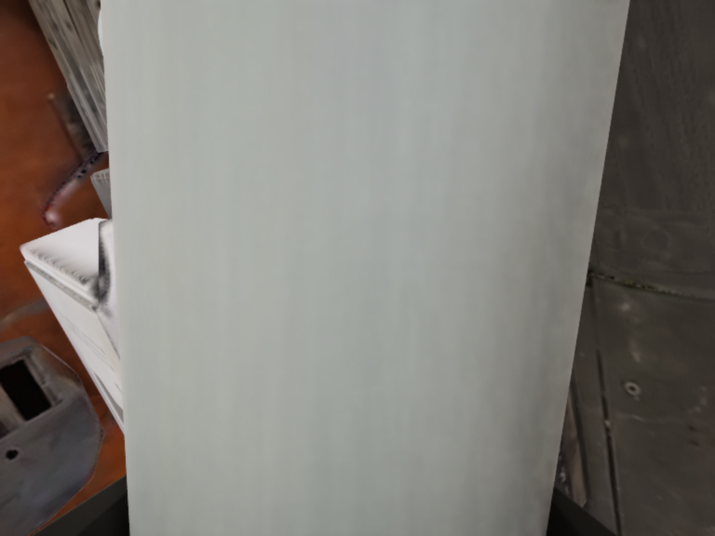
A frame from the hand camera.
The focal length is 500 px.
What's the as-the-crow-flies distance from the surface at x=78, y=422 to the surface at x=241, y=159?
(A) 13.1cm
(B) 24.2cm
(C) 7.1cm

B

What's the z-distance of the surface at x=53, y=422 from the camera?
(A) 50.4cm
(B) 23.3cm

B

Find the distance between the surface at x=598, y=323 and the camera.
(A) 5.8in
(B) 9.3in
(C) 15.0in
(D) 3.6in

B

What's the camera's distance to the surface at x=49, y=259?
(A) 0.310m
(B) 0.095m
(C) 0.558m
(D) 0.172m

D

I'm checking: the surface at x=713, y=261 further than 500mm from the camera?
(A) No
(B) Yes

A

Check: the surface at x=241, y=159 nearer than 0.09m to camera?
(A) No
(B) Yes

B

